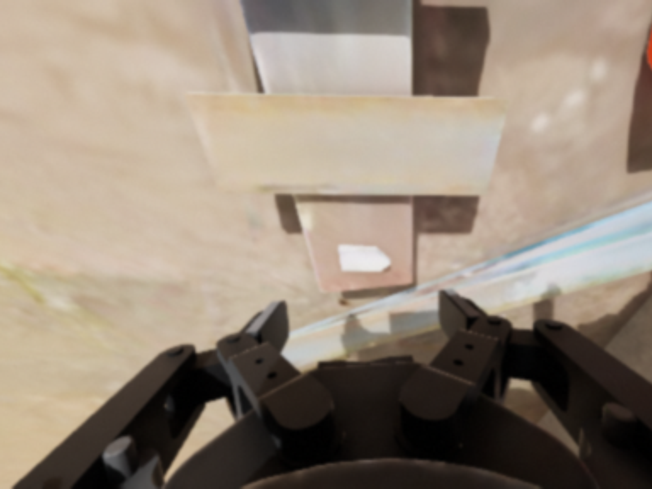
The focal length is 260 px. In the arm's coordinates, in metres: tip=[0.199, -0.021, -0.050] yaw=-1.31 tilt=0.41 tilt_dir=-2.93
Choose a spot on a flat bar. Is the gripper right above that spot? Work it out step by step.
Flat bar: pixel (503, 284)
Where the gripper would land: (361, 266)
Gap right in the image: about 0.132 m
Gap up in the image: about -0.058 m
Image right, in the arm's axes = (cos(yaw), sin(yaw)) = (cos(-1.31), sin(-1.31)) = (0.258, -0.966)
Image up, in the arm's axes = (-sin(yaw), cos(yaw)) = (0.966, 0.258)
Move = gap right * image right + gap up * image up = 0.132 * (0.258, -0.966) + (-0.058) * (0.966, 0.258) = (-0.022, -0.142) m
New position = tip + move = (0.199, -0.021) + (-0.022, -0.142) = (0.177, -0.163) m
Length of the move = sqrt((-0.022)^2 + (-0.142)^2) = 0.144 m
Lined up (within 0.02 m)? 0.144 >= 0.02, so no
